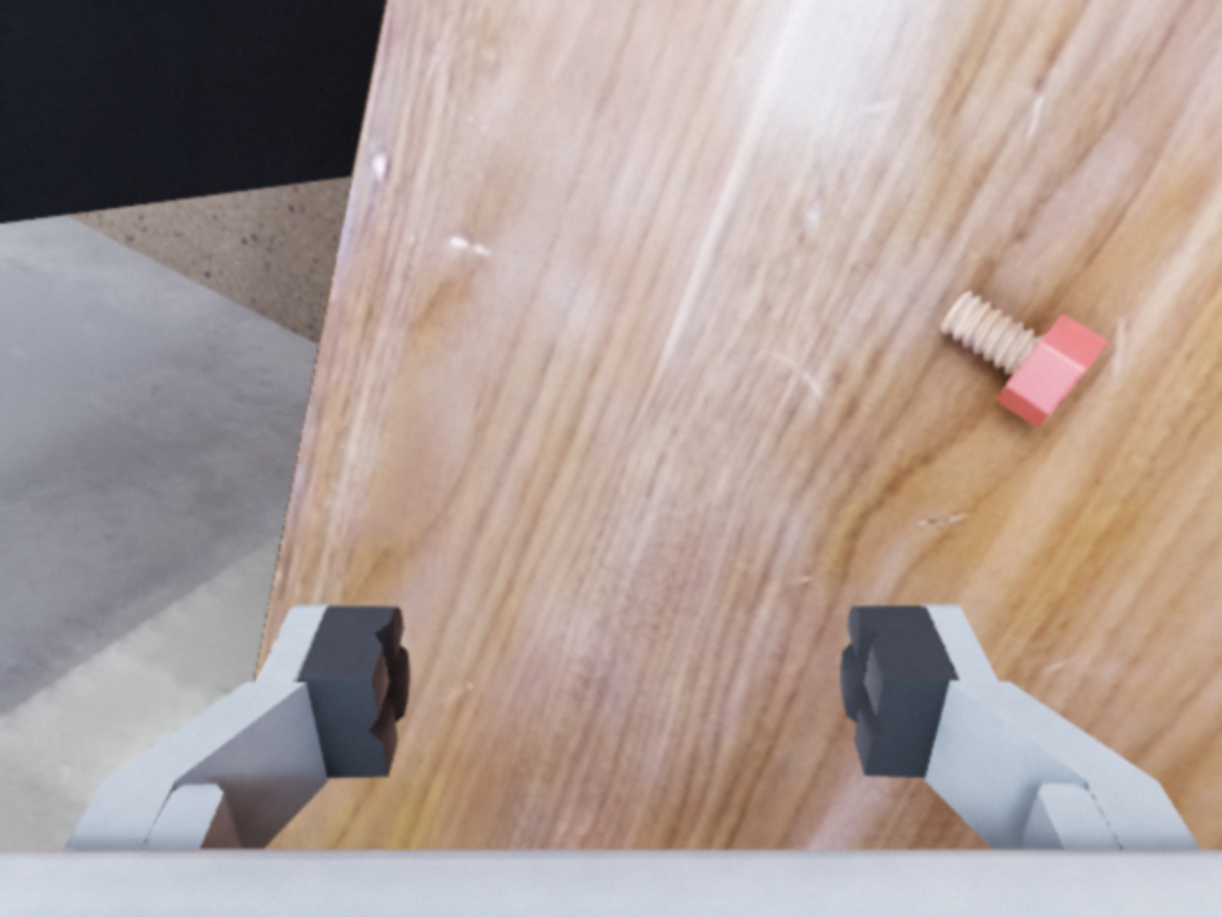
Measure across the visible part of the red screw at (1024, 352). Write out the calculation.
Physical size ≈ 3.4 cm
Edges: (954, 305), (1074, 386)
Size in pixels = √((1074 - 954)² + (386 - 305)²) = 145 px
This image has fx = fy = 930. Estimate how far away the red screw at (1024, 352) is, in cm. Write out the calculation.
Distance from the camera = focal length × physical size / size in pixels = 930 × 3.4 / 145 = 21.8 cm
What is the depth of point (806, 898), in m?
0.080
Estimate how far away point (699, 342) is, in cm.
26.4
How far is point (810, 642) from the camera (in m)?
0.286
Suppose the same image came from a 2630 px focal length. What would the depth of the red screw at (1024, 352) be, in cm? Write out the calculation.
Distance from the camera = focal length × physical size / size in pixels = 2630 × 3.4 / 145 = 61.7 cm
